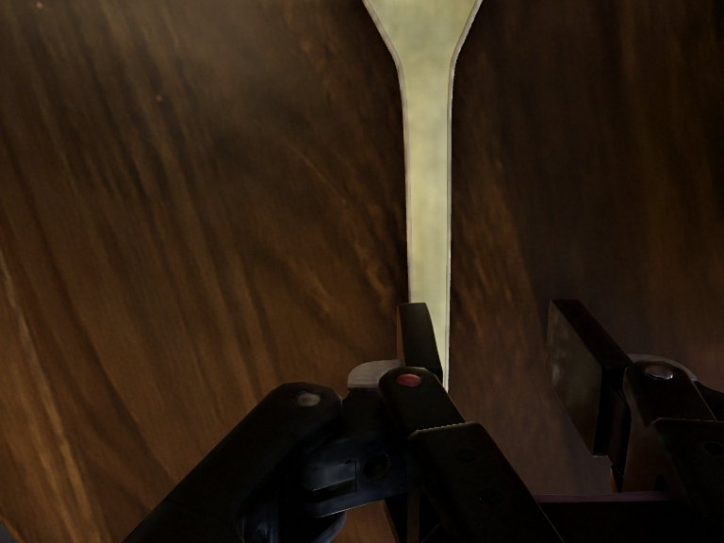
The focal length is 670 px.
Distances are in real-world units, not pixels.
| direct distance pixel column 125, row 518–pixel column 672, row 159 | 7.4 in |
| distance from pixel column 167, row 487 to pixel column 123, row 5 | 5.3 in |
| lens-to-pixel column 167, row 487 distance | 7.8 in |
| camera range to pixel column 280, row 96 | 7.1 in |
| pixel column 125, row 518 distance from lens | 7.8 in |
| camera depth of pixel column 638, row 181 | 7.4 in |
